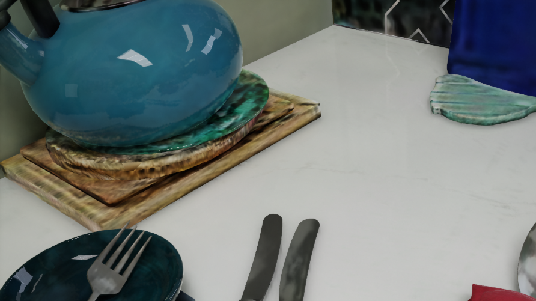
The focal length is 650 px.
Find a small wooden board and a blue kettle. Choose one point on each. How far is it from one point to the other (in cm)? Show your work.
Small wooden board: pixel (104, 188), depth ≈ 58.0 cm
Blue kettle: pixel (136, 90), depth ≈ 53.5 cm
Difference in the image plane ≈ 8.8 cm
Depth difference = 58.0 - 53.5 = 4.5 cm
Distance = sqrt(difference in the image plane^2 + depth difference^2) = sqrt(8.8^2 + 4.5^2) = 9.9 cm
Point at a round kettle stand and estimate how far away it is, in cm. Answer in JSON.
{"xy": [97, 166], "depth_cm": 58.8}
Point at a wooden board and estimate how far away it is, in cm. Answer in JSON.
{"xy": [50, 186], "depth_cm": 61.1}
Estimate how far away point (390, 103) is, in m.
0.730
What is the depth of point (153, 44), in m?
0.537
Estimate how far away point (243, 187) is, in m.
0.612
